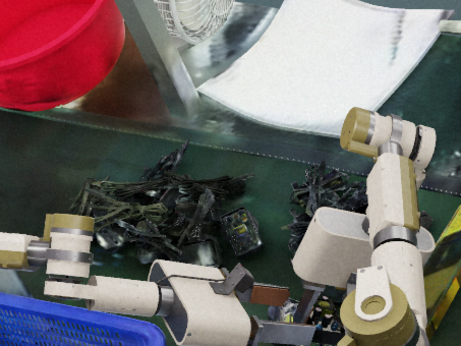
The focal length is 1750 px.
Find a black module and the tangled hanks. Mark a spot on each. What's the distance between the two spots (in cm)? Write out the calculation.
Black module: pixel (245, 228), depth ≈ 261.6 cm
Tangled hanks: pixel (131, 210), depth ≈ 270.0 cm
Offset in the image plane ≈ 16.9 cm
Depth offset = 270.0 - 261.6 = 8.4 cm
Total distance = sqrt(offset in the image plane^2 + depth offset^2) = sqrt(16.9^2 + 8.4^2) = 18.9 cm
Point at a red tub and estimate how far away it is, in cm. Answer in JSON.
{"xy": [17, 30], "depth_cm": 321.2}
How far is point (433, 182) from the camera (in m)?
2.587
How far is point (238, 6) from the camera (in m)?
3.047
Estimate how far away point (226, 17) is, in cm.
297.9
